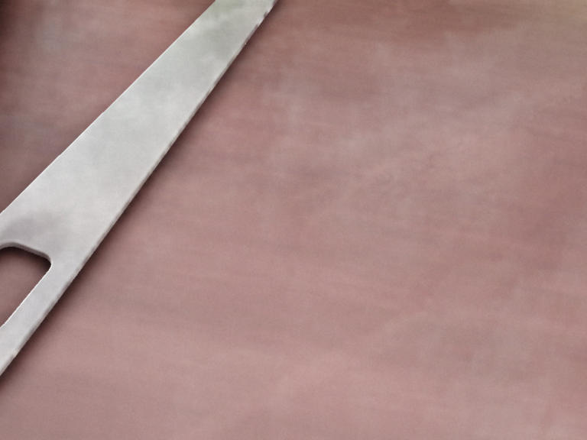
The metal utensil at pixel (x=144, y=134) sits 0.194 metres from the camera.
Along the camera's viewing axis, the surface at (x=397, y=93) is 0.213 metres out.
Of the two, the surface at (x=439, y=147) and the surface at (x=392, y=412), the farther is the surface at (x=439, y=147).
